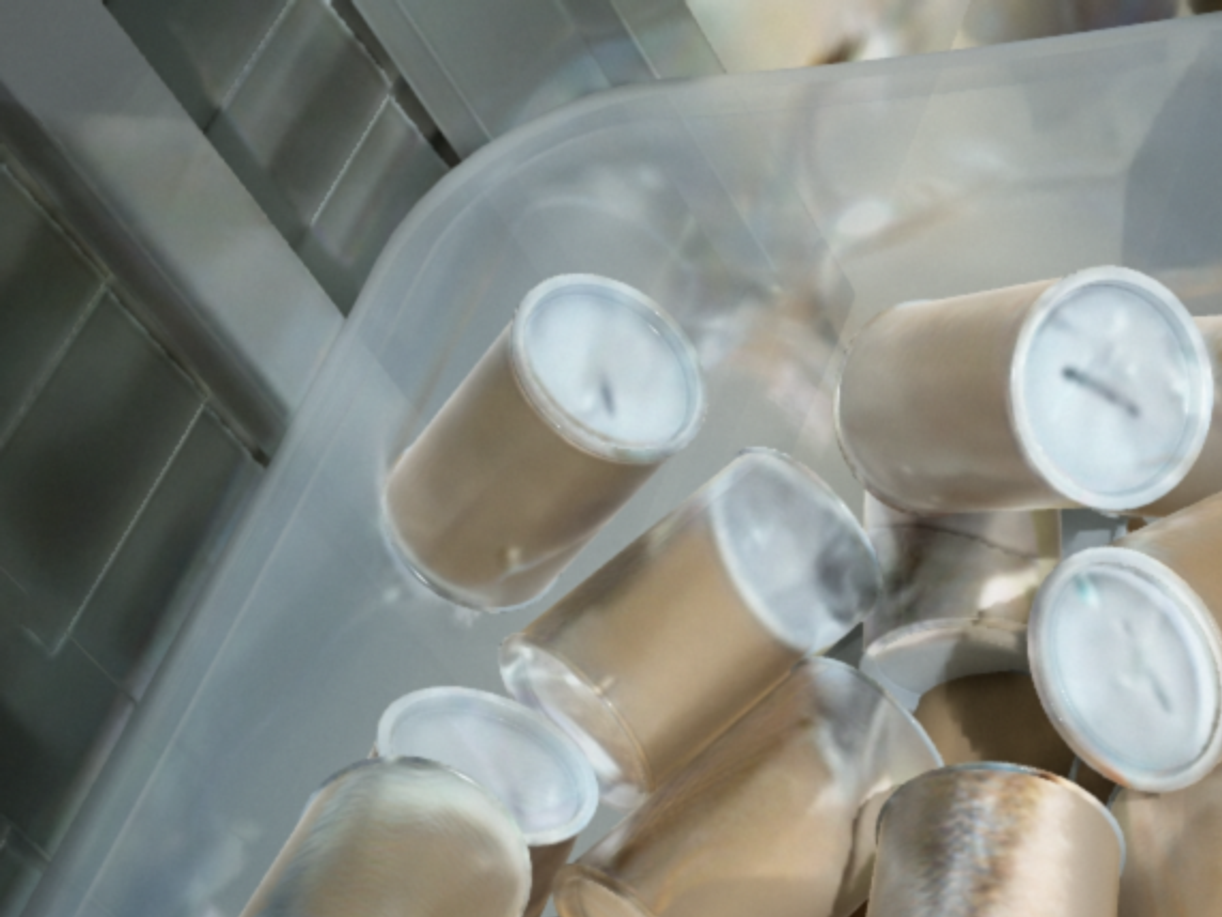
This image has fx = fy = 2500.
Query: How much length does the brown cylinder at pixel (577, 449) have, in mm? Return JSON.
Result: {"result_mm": 116}
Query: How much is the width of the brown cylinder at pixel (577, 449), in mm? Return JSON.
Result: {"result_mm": 61}
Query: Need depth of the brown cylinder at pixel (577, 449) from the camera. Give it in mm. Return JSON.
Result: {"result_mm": 719}
